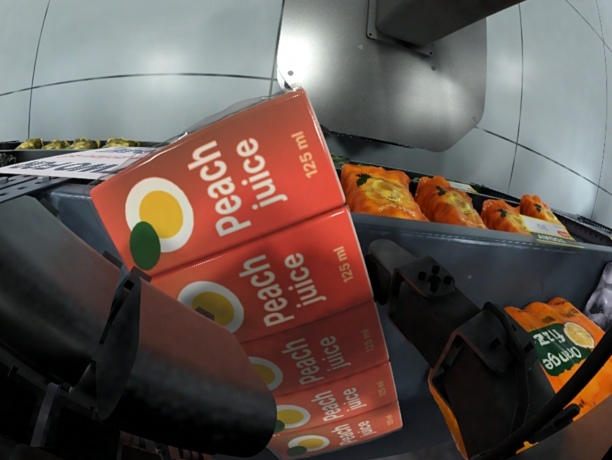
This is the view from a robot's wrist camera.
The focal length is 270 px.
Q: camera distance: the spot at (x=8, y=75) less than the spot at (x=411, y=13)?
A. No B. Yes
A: A
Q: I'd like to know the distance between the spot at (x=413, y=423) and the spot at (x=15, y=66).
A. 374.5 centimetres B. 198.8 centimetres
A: B
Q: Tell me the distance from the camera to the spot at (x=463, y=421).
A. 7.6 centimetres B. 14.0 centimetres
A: A
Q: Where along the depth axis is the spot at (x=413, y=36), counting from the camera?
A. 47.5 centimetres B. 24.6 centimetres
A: A
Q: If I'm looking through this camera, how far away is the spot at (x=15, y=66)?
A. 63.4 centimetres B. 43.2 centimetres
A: A
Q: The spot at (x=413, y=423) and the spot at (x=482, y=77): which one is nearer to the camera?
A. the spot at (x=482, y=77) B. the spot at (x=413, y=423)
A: B
